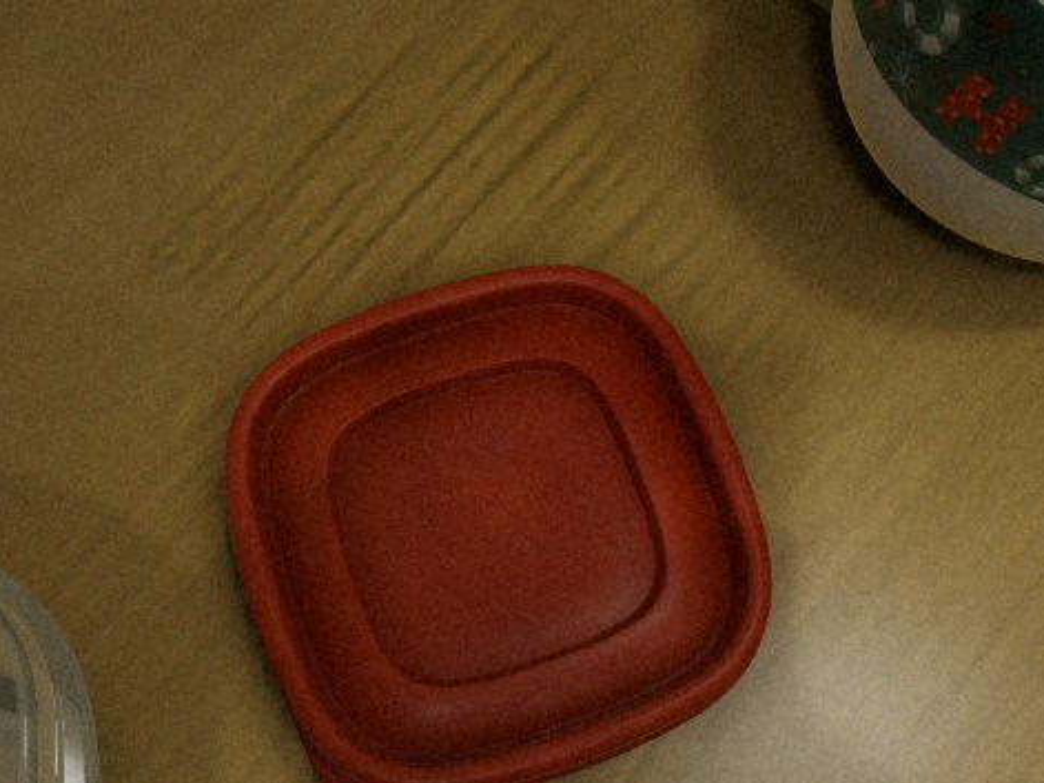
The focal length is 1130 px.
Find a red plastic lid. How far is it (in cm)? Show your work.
Position in the image: (431, 606)
Edges: (250, 613), (737, 451)
Apparent span = √((737 - 250)² + (613 - 451)²) = 513 px
Physical span ≈ 11.1 cm
Distance = focal length × physical span / apparent span = 1130 × 11.1 / 513 = 24.5 cm
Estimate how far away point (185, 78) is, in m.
0.29
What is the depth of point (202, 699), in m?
0.25
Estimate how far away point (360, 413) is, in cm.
25.5
